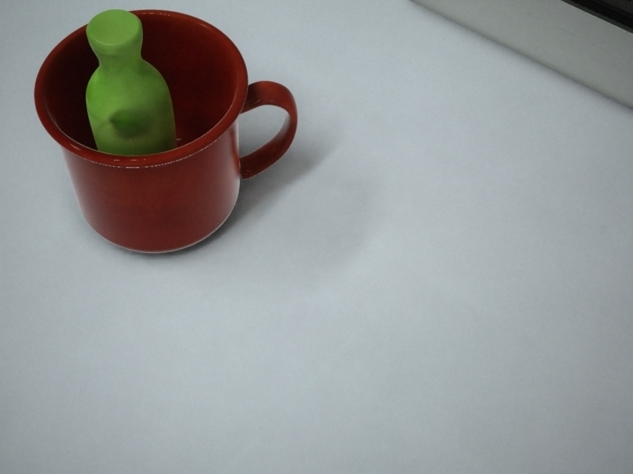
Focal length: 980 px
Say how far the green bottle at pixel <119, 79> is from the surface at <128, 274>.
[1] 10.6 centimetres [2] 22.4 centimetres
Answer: 1
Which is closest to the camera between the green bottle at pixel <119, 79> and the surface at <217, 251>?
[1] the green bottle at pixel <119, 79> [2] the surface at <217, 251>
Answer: 1
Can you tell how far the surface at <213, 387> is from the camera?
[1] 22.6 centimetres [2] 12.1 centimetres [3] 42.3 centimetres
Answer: 3
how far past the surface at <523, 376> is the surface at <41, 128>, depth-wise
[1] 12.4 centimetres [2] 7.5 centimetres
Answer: 2
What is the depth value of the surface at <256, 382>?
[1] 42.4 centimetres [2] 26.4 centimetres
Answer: 1
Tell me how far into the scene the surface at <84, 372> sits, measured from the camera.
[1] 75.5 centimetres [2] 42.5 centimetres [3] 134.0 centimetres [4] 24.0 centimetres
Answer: 2
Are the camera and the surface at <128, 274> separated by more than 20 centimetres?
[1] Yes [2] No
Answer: 1
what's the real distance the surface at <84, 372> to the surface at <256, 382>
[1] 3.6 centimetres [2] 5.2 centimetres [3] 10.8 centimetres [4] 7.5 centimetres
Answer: 4
